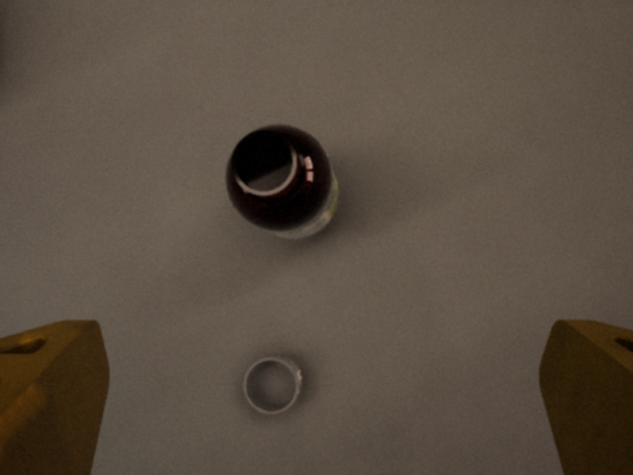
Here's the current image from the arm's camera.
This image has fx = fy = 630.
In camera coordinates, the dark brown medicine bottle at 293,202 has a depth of 0.26 meters.
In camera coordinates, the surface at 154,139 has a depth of 0.37 meters.
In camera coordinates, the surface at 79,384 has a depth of 0.09 meters.
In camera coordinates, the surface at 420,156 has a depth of 0.35 meters.
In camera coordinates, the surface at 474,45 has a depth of 0.35 meters.
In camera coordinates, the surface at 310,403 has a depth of 0.35 meters.
